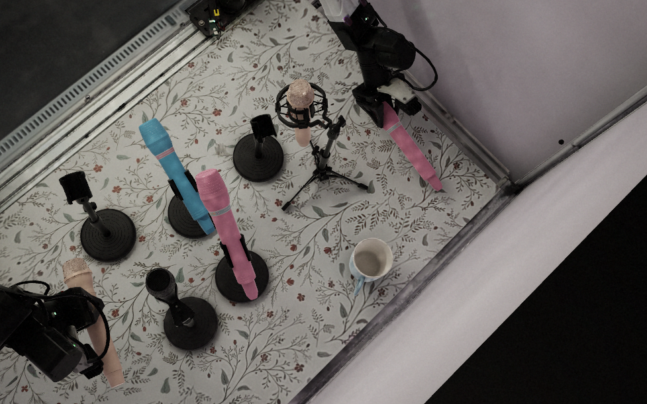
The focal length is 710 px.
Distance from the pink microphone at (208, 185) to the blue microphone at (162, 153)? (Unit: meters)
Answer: 0.21m
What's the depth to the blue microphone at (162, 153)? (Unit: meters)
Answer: About 1.28m from the camera.
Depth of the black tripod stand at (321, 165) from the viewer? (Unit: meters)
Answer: It's 1.48m away.
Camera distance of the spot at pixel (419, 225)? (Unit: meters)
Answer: Depth: 1.57m.
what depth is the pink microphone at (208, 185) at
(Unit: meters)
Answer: 1.11m, roughly.
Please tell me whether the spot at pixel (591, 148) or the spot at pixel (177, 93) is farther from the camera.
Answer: It would be the spot at pixel (177, 93).
